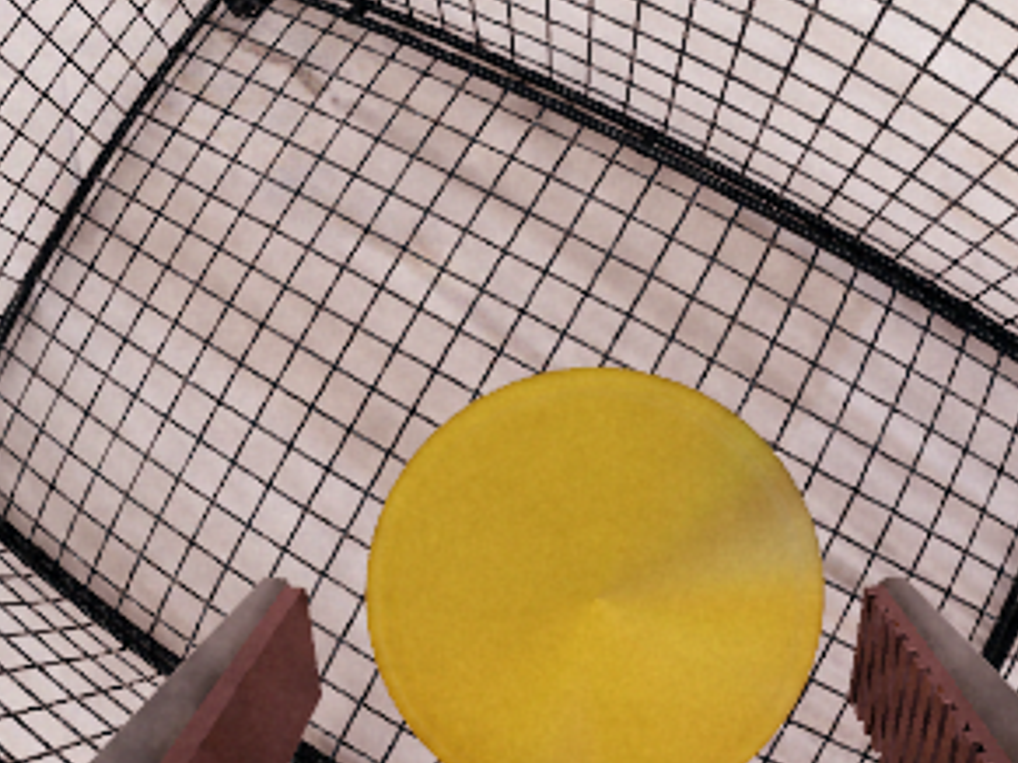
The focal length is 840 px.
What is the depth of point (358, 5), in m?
0.244
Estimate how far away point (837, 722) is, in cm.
20.7
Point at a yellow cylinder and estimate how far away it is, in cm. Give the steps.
Position in the image: (687, 610)
Endpoints: (434, 432), (755, 754)
Apparent size = √((755 − 434)² + (754 − 432)²) = 455 px
Real size ≈ 5.9 cm
Depth = focal length × real size / apparent size = 840 × 5.9 / 455 = 10.9 cm
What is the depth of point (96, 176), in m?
0.235
